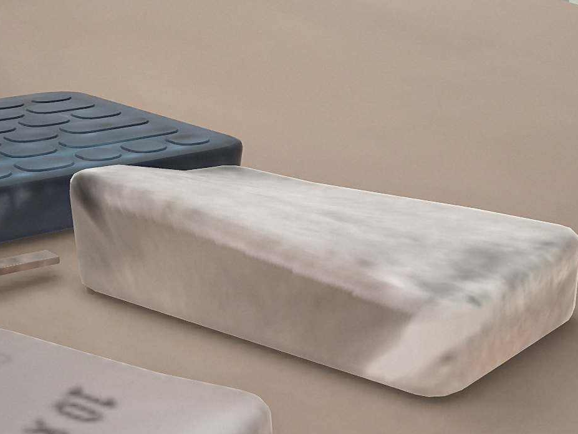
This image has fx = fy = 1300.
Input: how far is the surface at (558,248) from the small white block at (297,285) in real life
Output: Around 5.8 cm.
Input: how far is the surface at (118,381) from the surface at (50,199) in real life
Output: Around 14.0 cm.
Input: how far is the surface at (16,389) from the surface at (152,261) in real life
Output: Around 8.5 cm.
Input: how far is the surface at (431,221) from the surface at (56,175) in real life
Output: Around 11.0 cm.
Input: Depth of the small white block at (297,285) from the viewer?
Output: Depth: 26.3 cm.
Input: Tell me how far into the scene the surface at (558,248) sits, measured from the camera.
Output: Estimated at 27.6 cm.
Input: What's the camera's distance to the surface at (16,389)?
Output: Roughly 20.8 cm.
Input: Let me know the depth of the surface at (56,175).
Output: 34.8 cm or so.
